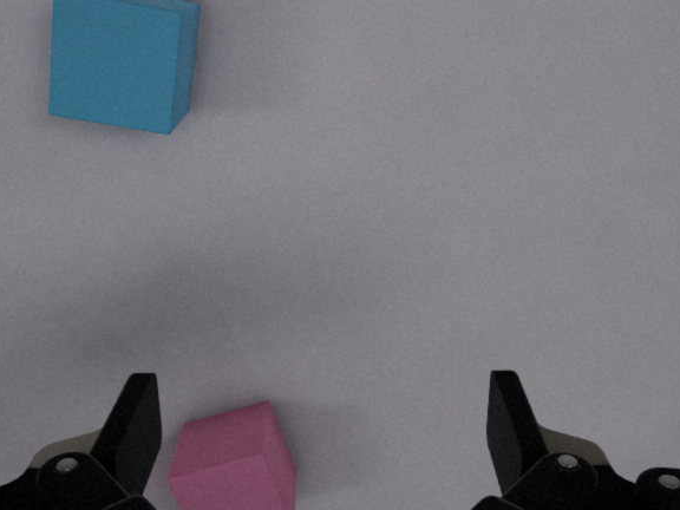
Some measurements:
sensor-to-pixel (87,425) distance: 52.2 cm
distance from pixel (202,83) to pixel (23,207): 13.3 cm
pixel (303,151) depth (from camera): 45.6 cm
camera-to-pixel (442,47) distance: 43.5 cm
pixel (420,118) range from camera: 45.0 cm
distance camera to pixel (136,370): 50.7 cm
